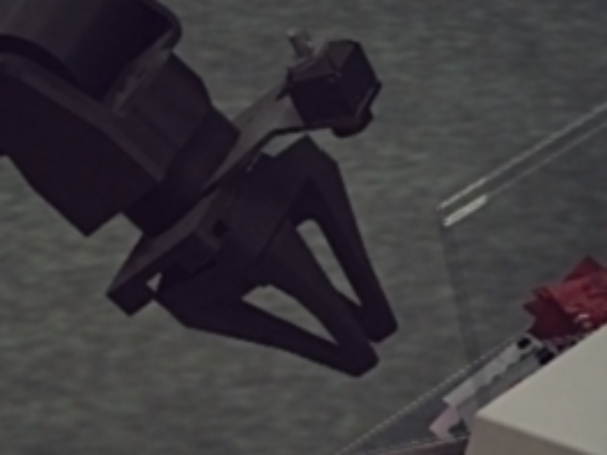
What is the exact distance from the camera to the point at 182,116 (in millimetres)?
1587

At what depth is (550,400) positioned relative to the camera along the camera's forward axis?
62.74 inches

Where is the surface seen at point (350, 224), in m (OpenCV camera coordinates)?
(0.019, -0.001, 1.631)

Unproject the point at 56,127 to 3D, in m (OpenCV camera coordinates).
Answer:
(-0.096, -0.039, 1.577)

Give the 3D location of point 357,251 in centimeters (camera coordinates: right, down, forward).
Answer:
(2.2, 1.0, 163.1)

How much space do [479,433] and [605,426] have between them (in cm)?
5.0

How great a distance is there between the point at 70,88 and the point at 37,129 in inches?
0.91

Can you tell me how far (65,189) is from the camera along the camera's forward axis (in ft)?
5.241

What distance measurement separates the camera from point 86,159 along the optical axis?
5.192 feet

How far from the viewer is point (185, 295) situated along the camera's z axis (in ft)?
5.307

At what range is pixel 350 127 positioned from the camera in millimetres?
1561

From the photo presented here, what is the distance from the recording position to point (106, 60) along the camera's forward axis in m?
1.590

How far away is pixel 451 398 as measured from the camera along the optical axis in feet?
5.512

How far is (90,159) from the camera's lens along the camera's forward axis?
5.189ft
